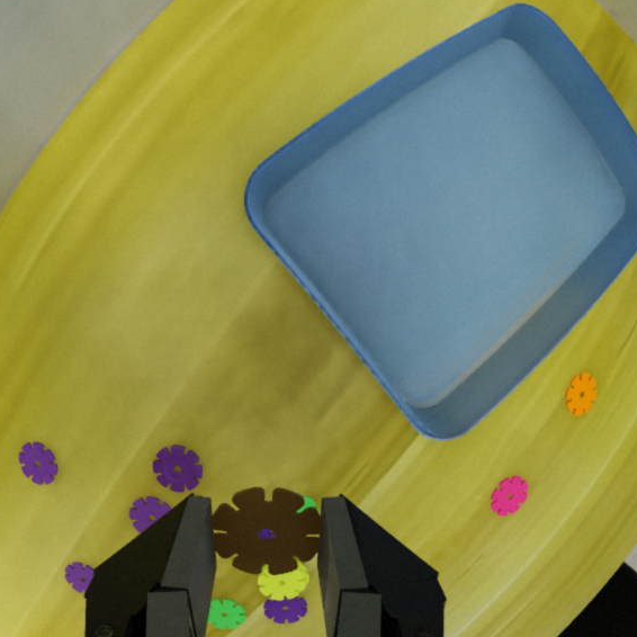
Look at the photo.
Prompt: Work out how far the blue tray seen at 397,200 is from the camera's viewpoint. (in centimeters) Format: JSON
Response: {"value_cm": 24.5}

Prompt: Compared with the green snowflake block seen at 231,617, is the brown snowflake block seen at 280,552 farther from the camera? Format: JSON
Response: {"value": false}

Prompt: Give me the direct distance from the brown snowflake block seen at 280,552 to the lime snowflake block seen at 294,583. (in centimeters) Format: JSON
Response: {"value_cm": 17.4}

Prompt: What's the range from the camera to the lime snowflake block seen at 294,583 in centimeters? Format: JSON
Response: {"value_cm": 24.2}

